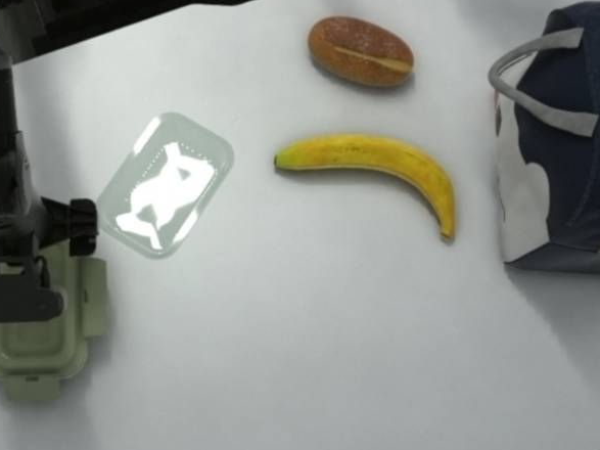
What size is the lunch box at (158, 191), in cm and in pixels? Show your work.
True size: about 15.0 cm
Edge pixels: (124, 244), (202, 126)
Size in pixels = sqrt((202 - 124)^2 + (244 - 126)^2) = 141 px
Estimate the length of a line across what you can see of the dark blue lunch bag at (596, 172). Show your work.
True size: about 27.3 cm
Edge pixels: (596, 1), (596, 274)
Size in pixels = 274 - 1 = 273 px
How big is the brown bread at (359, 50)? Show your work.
True size: about 11.8 cm
Edge pixels: (309, 32), (411, 70)
Size in pixels = sqrt((411 - 309)^2 + (70 - 32)^2) = 109 px
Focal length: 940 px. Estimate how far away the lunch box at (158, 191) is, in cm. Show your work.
Depth = focal length * true size / size in pixels = 940 * 15.0 / 141 = 100.0 cm
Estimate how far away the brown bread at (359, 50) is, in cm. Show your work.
Depth = focal length * true size / size in pixels = 940 * 11.8 / 109 = 101.8 cm
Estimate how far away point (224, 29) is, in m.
1.076
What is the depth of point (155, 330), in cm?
95.3
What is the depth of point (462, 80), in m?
1.047
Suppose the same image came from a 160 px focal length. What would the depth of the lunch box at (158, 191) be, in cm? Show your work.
Depth = focal length * true size / size in pixels = 160 * 15.0 / 141 = 17.0 cm
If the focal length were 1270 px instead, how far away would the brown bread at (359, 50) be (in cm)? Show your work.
Depth = focal length * true size / size in pixels = 1270 * 11.8 / 109 = 137.5 cm
